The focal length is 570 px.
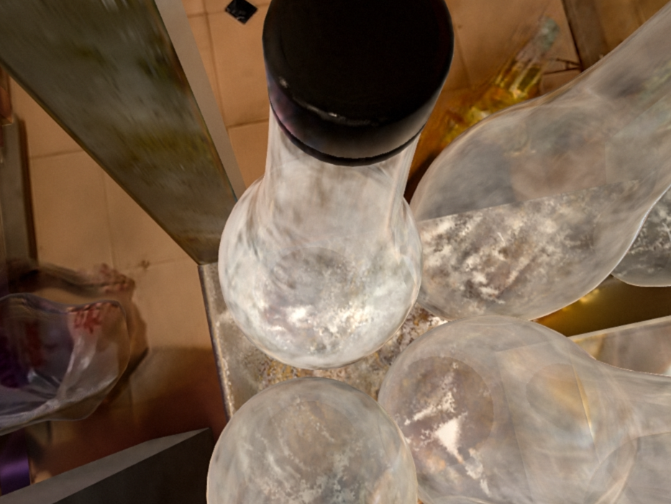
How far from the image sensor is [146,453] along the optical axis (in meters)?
0.86

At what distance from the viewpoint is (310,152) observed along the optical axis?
100mm

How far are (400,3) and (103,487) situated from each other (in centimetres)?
63.3

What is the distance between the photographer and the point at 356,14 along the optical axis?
0.09 m

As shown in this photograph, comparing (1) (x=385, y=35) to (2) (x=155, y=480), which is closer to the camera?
(1) (x=385, y=35)

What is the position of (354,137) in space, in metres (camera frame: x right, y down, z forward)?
(0.003, -0.018, 0.089)

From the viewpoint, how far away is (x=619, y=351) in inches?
10.61

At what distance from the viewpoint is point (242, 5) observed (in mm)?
1505

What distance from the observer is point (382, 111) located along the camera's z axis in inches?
3.36

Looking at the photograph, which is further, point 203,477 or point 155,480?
point 203,477

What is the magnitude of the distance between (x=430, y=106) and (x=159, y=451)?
33.49 inches

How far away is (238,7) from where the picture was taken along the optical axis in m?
1.50

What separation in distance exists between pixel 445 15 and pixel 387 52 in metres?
0.01

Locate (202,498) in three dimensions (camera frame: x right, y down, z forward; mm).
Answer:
(-246, 455, 1035)

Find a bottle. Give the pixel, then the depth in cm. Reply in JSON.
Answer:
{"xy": [500, 243], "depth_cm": 21.9}

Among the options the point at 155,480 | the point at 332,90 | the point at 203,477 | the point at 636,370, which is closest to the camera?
the point at 332,90

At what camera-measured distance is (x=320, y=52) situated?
8.7 centimetres
